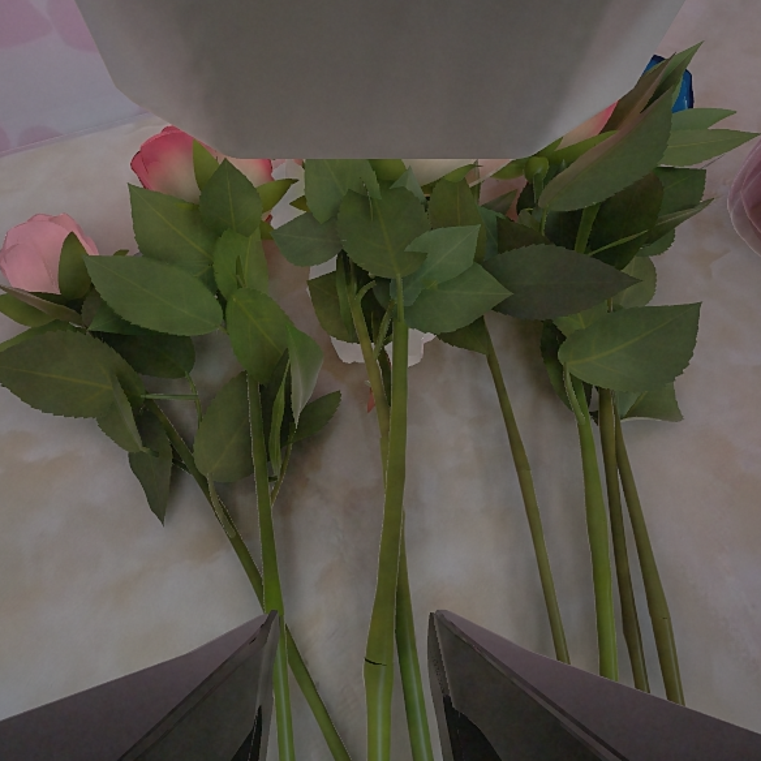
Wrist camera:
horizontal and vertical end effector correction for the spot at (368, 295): 0.2 inches right, 3.5 inches up
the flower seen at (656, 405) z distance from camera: 6.4 inches
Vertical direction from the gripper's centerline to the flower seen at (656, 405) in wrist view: up
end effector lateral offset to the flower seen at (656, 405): 4.9 inches right
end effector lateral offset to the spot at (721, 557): 5.2 inches right
